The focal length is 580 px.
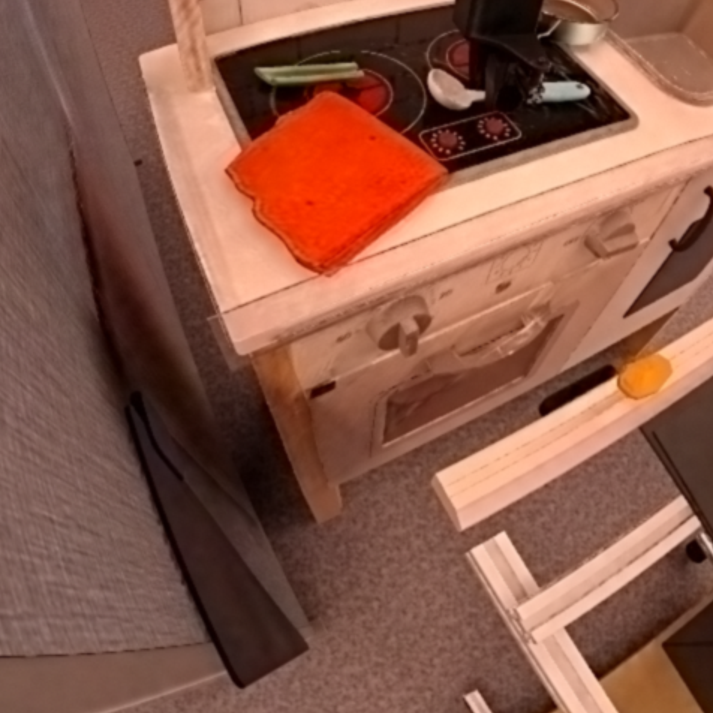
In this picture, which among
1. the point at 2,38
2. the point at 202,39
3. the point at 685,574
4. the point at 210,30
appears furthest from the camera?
the point at 685,574

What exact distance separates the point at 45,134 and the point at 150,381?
0.712 ft

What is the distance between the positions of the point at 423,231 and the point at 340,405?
0.178 metres

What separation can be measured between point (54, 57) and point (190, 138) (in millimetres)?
243

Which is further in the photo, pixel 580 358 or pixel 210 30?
pixel 580 358

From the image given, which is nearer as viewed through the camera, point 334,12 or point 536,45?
point 536,45

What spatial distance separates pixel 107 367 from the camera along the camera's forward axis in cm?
33.7

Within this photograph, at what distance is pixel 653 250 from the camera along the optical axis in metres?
0.512

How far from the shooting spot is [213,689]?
766mm

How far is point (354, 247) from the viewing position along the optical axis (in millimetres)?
317

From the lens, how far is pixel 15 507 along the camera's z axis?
0.485 feet

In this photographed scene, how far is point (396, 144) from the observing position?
34.2cm

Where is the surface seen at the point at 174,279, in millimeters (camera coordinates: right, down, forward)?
(-349, -140, 1069)

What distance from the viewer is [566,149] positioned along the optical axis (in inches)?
14.04

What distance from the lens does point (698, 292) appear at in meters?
1.054

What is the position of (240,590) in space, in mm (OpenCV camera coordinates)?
(-89, 174, 405)

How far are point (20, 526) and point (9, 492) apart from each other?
0.034ft
